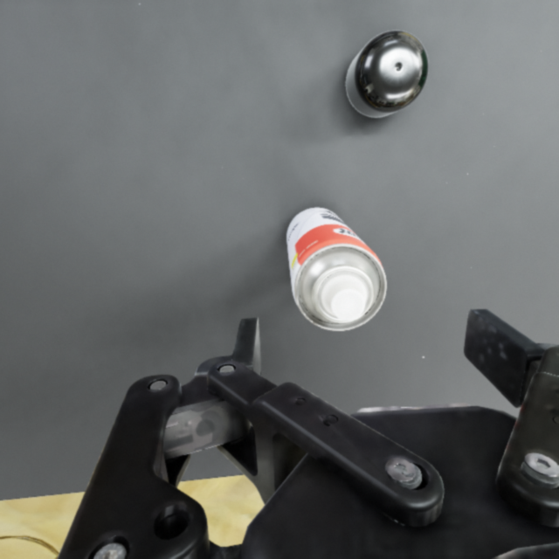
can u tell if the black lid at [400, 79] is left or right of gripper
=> right
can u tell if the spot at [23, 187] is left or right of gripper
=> left
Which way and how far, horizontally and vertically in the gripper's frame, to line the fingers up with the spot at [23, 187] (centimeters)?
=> 25.4 cm to the left, then 4.5 cm up
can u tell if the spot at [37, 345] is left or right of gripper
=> left
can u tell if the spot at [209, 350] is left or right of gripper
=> left
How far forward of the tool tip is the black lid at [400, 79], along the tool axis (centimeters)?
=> 12.6 cm
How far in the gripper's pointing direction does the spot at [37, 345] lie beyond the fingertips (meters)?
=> 0.182 m
